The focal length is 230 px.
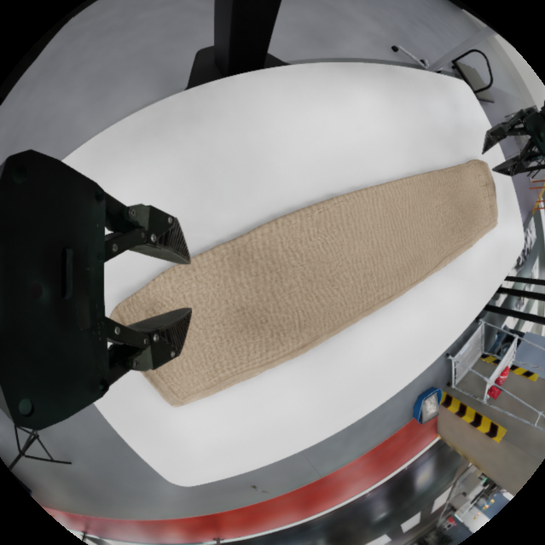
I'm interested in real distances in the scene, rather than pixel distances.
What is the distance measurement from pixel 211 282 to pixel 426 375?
1.896 m

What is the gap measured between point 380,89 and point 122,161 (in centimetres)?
44.5

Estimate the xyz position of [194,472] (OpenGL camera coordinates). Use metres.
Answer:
(-0.137, -0.349, -0.272)

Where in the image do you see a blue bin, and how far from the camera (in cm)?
(422, 396), 135.8 cm

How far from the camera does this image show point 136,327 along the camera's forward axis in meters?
0.126

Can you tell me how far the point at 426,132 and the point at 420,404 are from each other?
1.901 m

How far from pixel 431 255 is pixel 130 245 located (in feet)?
1.275

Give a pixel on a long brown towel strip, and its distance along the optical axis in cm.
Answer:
[337,244], 27.6 cm

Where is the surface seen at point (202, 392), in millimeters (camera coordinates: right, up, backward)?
(-91, -157, -258)

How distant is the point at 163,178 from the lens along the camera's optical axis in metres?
0.242

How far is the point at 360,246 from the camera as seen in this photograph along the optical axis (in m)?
0.283

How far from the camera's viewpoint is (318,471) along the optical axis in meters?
1.285

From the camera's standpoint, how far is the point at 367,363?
1.017 feet

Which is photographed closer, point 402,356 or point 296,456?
point 402,356

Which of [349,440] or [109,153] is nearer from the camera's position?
[109,153]

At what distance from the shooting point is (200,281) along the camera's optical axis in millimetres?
249

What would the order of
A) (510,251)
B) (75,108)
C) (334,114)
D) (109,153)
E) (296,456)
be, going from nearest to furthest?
1. (109,153)
2. (334,114)
3. (510,251)
4. (75,108)
5. (296,456)

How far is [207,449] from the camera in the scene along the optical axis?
274mm

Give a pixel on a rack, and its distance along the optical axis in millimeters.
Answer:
(489, 380), 954 millimeters

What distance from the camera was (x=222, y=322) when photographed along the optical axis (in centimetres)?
25.8
